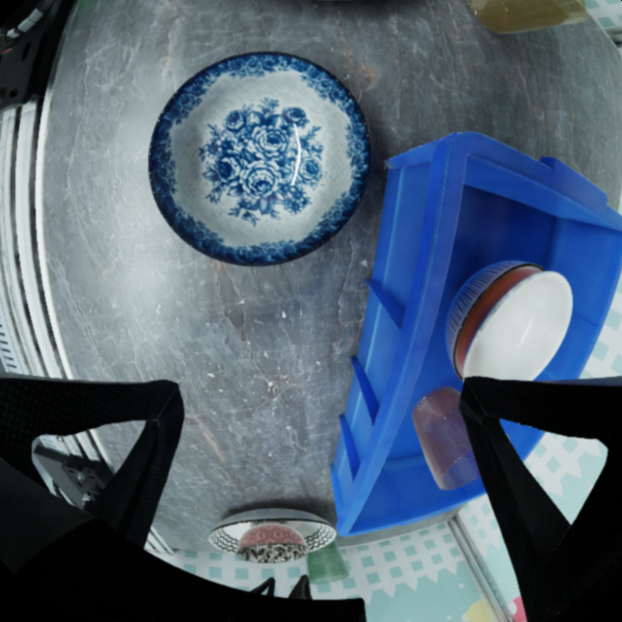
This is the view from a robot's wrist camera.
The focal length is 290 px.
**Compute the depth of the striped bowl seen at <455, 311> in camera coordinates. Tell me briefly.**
Somewhere near 19.2cm.

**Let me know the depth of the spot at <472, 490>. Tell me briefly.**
About 28.2cm from the camera.

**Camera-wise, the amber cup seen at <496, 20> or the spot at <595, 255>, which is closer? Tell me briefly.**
Should be the amber cup seen at <496, 20>.

